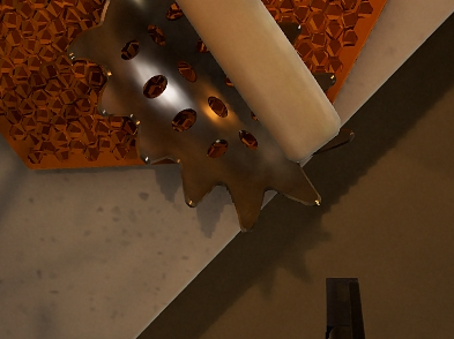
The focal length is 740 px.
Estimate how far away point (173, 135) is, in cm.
23.8
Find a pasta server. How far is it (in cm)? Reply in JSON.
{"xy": [291, 182], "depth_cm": 23.6}
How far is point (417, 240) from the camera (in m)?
0.470
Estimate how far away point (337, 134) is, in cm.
22.8
